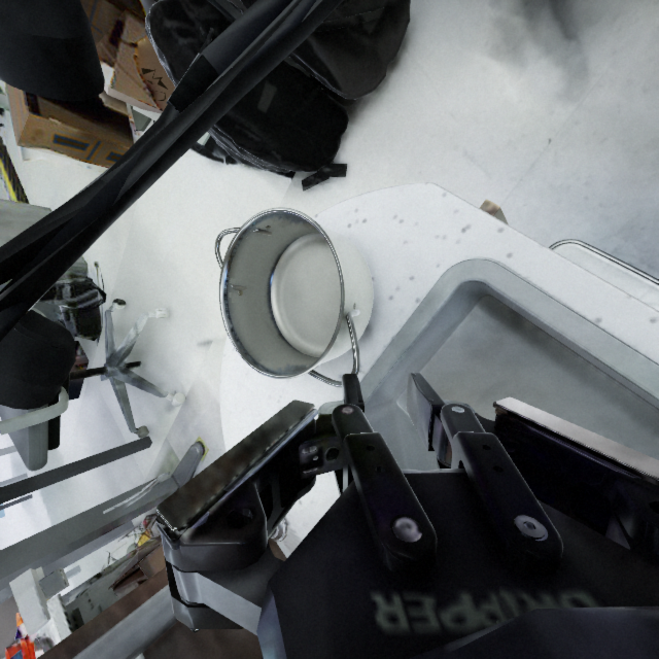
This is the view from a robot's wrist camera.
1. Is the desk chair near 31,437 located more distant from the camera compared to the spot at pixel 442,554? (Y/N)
Y
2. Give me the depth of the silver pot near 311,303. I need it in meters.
approximately 0.296 meters
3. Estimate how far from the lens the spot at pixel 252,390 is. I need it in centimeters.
approximately 35.5 centimeters
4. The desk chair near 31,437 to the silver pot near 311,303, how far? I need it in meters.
approximately 1.445 meters
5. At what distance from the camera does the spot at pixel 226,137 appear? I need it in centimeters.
approximately 86.8 centimeters
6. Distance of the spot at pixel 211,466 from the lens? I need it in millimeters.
approximately 83 millimeters
